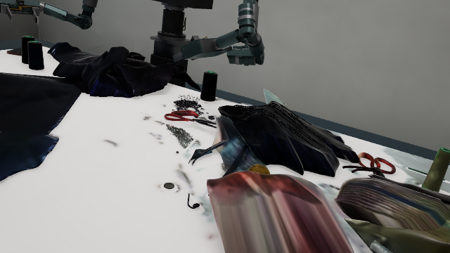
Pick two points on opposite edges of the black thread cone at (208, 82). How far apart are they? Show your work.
Physical size ≈ 11.4 cm
Endpoints: (207, 101), (210, 71)
Size in the image = √((210 − 207)² + (101 − 71)²) = 30 px
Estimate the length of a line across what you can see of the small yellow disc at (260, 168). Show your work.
Physical size ≈ 4.1 cm
Endpoints: (250, 166), (269, 170)
Size in the image = √((269 − 250)² + (170 − 166)²) = 19 px
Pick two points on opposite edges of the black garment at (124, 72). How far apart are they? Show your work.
Physical size ≈ 54.5 cm
Endpoints: (56, 67), (190, 77)
Size in the image = √((190 − 56)² + (77 − 67)²) = 134 px
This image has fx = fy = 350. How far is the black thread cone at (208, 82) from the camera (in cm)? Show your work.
Depth = focal length × physical size / size in the image = 350 × 11.4 / 30 = 133.0 cm
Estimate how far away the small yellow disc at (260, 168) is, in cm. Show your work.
Depth = focal length × physical size / size in the image = 350 × 4.1 / 19 = 75.5 cm
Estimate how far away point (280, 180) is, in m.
0.712
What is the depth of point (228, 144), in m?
0.975
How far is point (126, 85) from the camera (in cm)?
126.7
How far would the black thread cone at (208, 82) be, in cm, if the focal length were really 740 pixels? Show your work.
Depth = focal length × physical size / size in the image = 740 × 11.4 / 30 = 281.2 cm
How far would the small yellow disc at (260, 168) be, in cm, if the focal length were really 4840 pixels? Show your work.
Depth = focal length × physical size / size in the image = 4840 × 4.1 / 19 = 1044.4 cm
